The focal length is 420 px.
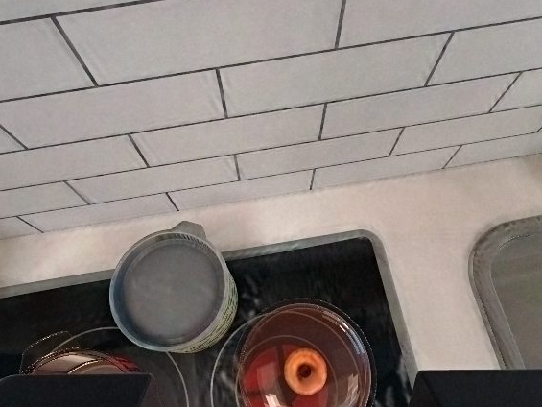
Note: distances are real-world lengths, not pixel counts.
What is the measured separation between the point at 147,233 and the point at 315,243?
120 mm

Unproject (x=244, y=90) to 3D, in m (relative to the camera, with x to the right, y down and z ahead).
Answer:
(-0.012, -0.051, 0.185)

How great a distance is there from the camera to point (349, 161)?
274mm

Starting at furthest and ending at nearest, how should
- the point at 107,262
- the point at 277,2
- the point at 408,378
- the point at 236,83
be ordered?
the point at 107,262 > the point at 408,378 > the point at 236,83 > the point at 277,2

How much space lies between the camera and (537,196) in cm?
30.3

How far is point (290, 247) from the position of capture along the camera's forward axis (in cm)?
28.8

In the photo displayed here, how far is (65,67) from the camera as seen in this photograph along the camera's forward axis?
154 mm

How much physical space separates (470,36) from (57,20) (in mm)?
162

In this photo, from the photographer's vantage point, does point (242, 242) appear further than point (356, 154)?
Yes

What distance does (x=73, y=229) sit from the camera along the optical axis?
300mm

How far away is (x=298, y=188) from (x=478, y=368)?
0.527ft

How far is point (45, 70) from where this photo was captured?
15.3 centimetres

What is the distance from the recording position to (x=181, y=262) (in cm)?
23.9

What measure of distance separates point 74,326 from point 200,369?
3.48 inches

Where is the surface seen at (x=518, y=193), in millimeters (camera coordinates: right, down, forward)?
(177, -7, 304)

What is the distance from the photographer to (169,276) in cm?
23.6

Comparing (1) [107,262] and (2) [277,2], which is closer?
(2) [277,2]
